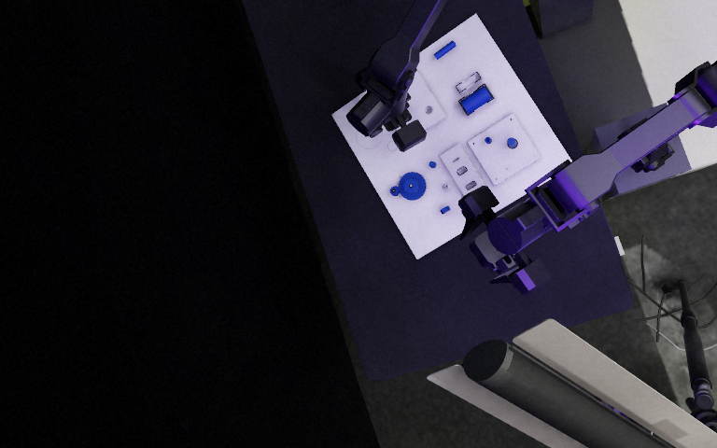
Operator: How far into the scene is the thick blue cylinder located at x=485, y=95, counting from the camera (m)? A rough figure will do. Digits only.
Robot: 1.3
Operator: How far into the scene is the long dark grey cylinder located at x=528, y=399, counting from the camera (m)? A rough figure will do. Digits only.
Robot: 0.5
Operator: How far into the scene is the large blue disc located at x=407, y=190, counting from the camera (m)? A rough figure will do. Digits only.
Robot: 1.4
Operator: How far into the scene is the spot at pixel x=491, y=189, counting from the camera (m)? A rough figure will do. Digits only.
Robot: 1.4
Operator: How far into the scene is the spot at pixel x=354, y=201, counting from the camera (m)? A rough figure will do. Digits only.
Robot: 1.5
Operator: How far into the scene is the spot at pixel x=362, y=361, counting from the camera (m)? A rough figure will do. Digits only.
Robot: 1.5
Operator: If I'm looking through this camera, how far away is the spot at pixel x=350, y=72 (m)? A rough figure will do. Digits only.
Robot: 1.5
